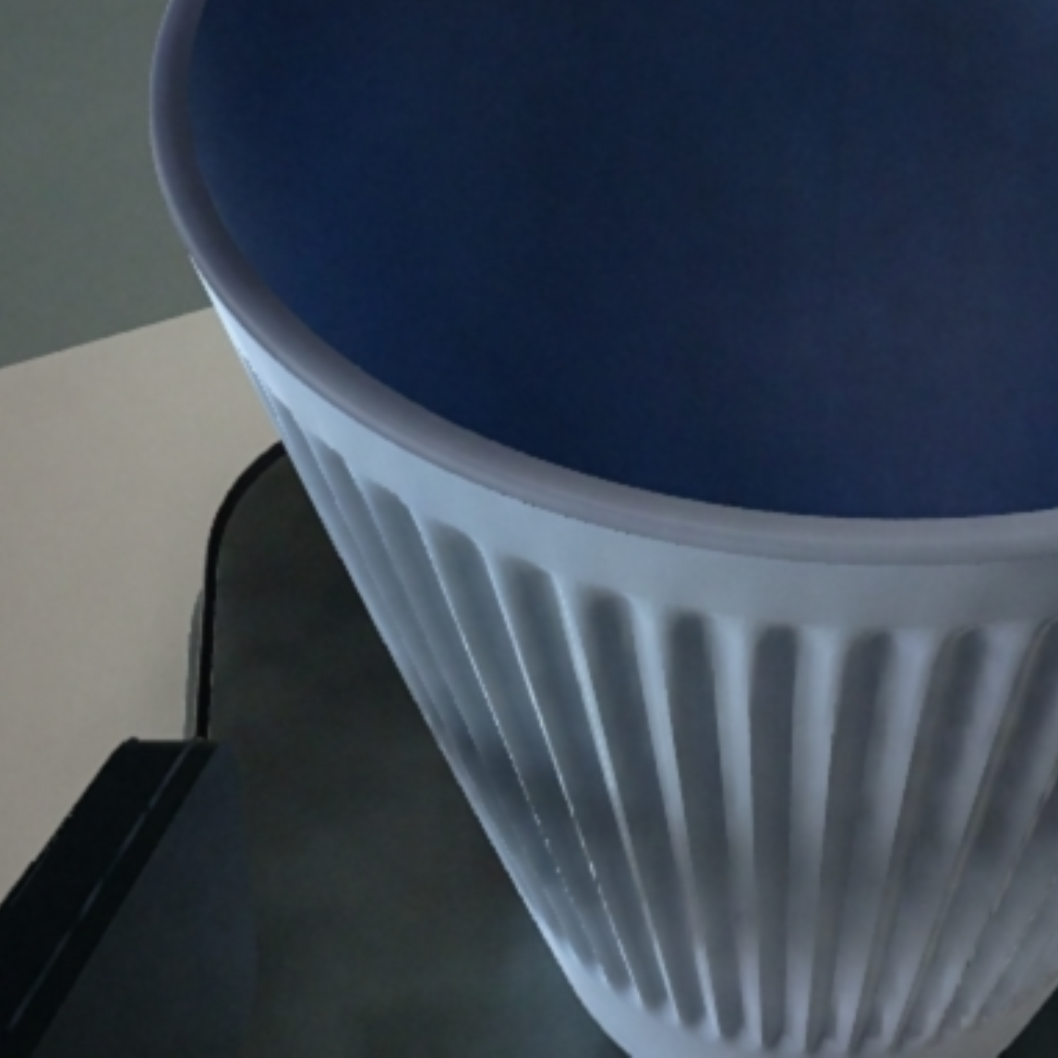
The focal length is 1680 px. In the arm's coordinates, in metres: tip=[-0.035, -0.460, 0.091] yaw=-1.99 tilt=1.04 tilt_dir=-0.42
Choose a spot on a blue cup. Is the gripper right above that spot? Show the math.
Blue cup: pixel (768, 148)
Going straight down, the gripper lands at: (830, 1002)
Offset right in the picture: about -0.005 m
Offset up in the picture: about 0.053 m
Picture right, in the arm's axes = (cos(yaw), sin(yaw)) = (cos(-1.99), sin(-1.99)) = (-0.407, -0.913)
Picture up, in the arm's axes = (-sin(yaw), cos(yaw)) = (0.913, -0.407)
Move = offset right * picture right + offset up * picture up = -0.005 * (-0.407, -0.913) + 0.053 * (0.913, -0.407) = (0.050, -0.017) m
New position = tip + move = (-0.035, -0.460) + (0.050, -0.017) = (0.015, -0.477) m
Length of the move = sqrt(0.050^2 + (-0.017)^2) = 0.053 m
Lined up (within 0.02 m)? 0.053 >= 0.02, so no
